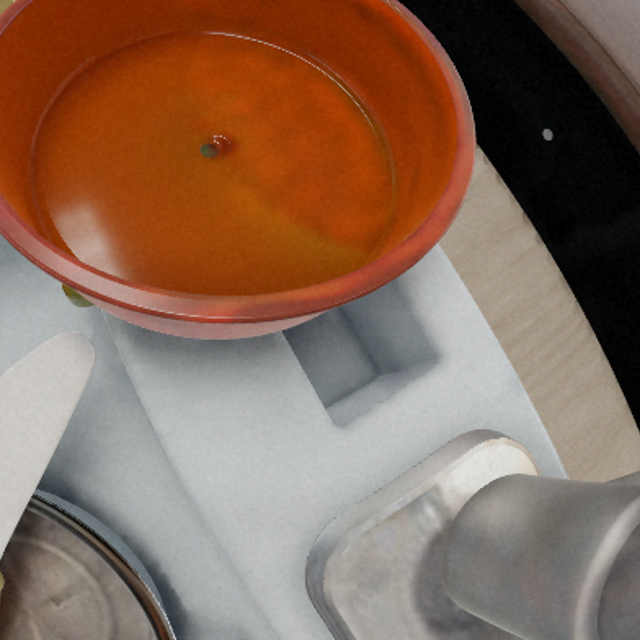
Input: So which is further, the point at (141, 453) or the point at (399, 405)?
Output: It's the point at (141, 453).
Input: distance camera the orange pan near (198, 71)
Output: It's about 9.5 centimeters away.
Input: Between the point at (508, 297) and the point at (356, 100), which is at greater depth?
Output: Probably the point at (508, 297).
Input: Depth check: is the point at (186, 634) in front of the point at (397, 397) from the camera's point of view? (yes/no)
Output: No
